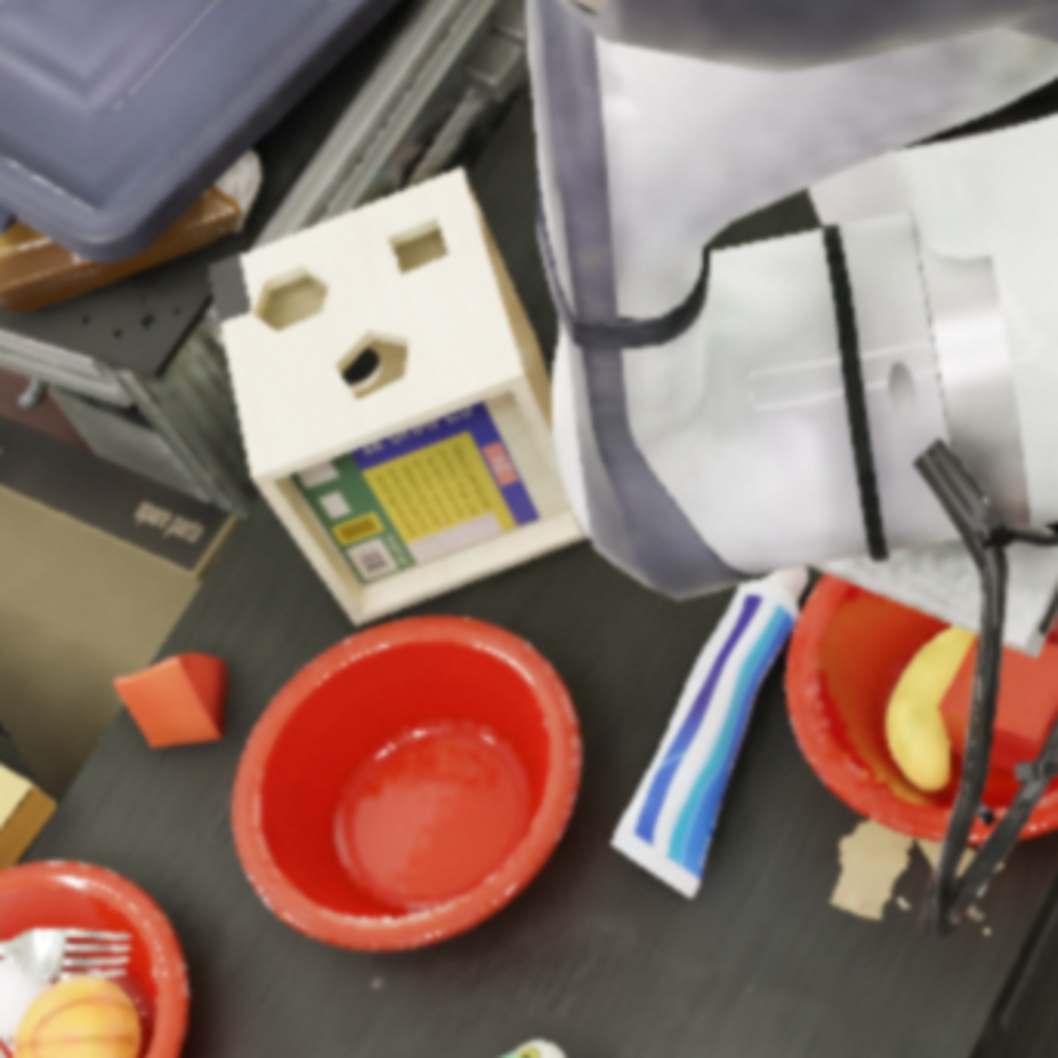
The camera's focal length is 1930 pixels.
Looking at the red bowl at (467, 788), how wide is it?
~17.7 cm.
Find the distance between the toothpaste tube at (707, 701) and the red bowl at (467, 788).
~13.5 cm.
